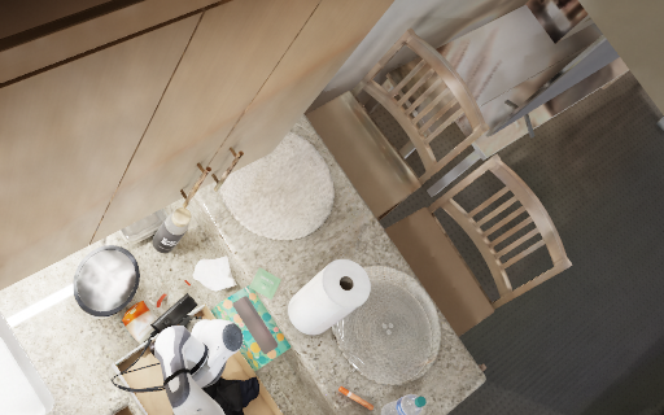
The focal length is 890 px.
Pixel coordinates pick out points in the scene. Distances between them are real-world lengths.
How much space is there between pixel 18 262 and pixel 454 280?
1.885m

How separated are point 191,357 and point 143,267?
0.571 m

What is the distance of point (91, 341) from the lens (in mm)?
2511

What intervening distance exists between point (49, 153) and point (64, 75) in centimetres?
24.5

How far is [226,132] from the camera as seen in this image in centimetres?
185.8

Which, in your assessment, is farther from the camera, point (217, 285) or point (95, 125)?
point (217, 285)

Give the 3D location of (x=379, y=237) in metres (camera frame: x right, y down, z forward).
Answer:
(0.153, 0.099, 2.886)

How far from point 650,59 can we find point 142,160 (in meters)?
0.910

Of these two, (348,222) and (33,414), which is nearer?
(33,414)

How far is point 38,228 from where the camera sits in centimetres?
166.1

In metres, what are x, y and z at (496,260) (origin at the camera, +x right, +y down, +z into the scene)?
(0.610, 0.195, 3.311)

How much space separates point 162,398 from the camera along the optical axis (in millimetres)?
2522

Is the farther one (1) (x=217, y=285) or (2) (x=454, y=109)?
(2) (x=454, y=109)

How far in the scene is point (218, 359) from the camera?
7.203 feet

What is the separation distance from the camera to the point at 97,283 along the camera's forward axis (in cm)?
244.5

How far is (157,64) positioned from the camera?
130.0cm

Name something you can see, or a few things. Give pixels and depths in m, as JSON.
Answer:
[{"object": "chair", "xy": [433, 258], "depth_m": 3.319}, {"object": "cabinet door", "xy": [79, 164], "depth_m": 1.481}, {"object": "clear round disc", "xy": [372, 333], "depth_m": 2.703}, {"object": "white paper towel roll", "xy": [308, 306], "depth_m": 2.520}]

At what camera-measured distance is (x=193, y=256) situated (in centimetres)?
273.3
